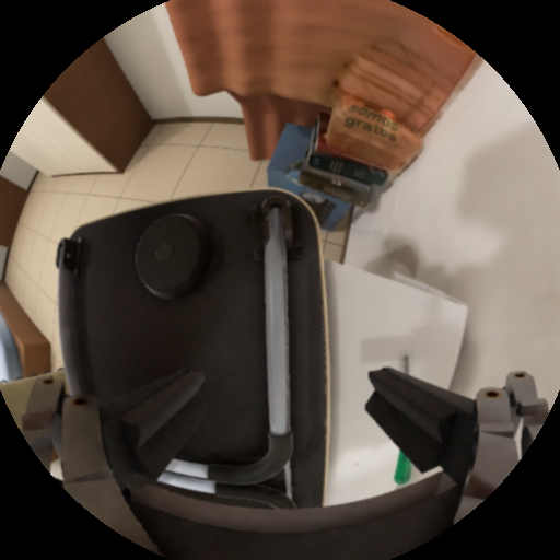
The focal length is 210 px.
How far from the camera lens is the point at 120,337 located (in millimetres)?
164

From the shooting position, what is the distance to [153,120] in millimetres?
1063

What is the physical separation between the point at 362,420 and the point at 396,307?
121 millimetres

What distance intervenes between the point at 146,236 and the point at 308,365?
0.617ft

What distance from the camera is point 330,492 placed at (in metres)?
0.152

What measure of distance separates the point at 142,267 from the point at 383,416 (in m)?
0.204

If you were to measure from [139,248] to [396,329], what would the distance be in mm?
259

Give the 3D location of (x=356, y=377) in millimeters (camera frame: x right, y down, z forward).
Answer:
(72, 93, 173)

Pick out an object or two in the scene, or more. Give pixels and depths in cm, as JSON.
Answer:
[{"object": "green book", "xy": [325, 164], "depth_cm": 52.8}, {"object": "grey book", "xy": [340, 178], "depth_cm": 56.0}, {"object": "orange plastic bag", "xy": [369, 137], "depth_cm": 37.5}]

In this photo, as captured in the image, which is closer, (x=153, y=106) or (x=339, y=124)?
(x=339, y=124)

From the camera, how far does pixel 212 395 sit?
0.160m

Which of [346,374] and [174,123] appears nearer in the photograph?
[346,374]

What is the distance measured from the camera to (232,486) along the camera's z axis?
129mm

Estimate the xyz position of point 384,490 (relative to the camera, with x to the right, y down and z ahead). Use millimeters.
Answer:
(143, 287, 150)

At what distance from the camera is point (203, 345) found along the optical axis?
0.545 feet

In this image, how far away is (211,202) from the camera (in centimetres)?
18.2

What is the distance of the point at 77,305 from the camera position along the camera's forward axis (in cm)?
16.7

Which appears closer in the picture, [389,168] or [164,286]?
[164,286]
